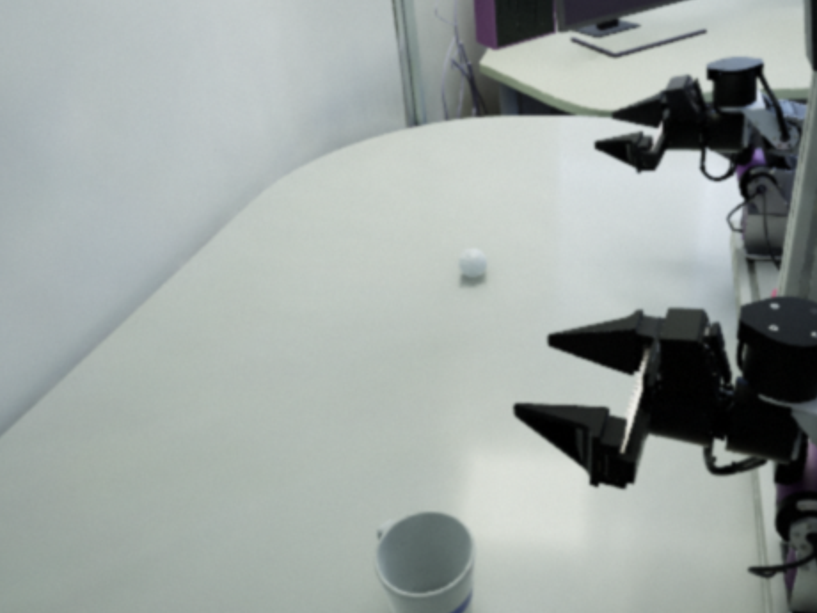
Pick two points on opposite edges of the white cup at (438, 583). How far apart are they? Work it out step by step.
Real size ~ 7.7 cm
Edges: (380, 583), (473, 583)
Size in the image = 473 - 380 = 93 px
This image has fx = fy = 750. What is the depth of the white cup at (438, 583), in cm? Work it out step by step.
Distance from the camera = focal length * real size / size in the image = 750 * 7.7 / 93 = 62.1 cm
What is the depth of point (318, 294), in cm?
112.8
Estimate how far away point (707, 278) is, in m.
1.111
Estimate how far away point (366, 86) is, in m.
1.644
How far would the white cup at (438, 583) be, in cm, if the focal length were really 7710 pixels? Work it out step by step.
Distance from the camera = focal length * real size / size in the image = 7710 * 7.7 / 93 = 638.4 cm
